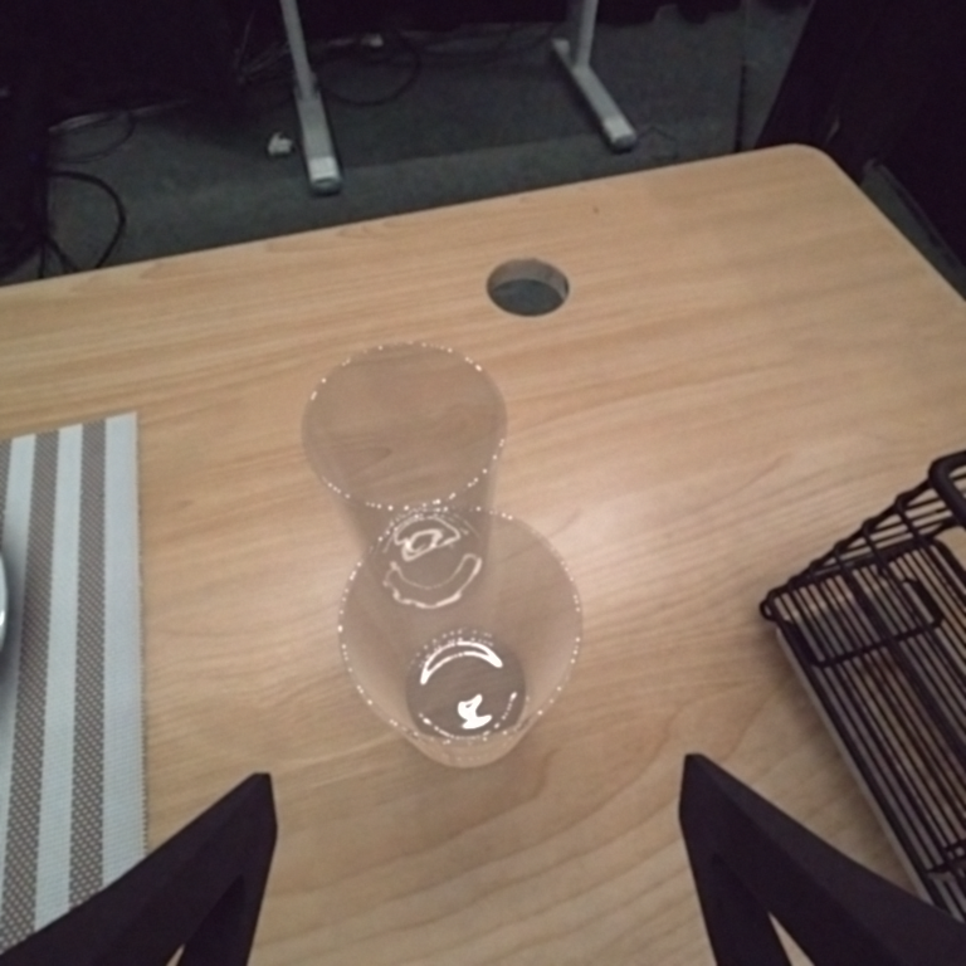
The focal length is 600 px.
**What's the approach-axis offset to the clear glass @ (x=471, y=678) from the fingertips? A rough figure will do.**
12 cm

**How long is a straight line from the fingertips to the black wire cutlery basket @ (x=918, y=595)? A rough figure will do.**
22 cm

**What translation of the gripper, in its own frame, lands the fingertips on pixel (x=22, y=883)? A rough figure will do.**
16 cm left, 12 cm down, 8 cm forward

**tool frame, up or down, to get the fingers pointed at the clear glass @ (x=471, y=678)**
down

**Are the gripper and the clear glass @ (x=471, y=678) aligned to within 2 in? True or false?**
false

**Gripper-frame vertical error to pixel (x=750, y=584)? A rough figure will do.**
4 cm down

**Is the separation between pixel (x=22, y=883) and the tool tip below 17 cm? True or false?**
false

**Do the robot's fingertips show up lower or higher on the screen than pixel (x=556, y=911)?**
higher

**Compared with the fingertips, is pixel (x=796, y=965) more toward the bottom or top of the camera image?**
bottom

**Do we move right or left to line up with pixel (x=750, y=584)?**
right

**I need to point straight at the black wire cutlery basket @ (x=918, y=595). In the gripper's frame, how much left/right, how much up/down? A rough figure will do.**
17 cm right, 3 cm down

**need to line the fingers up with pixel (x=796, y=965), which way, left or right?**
right

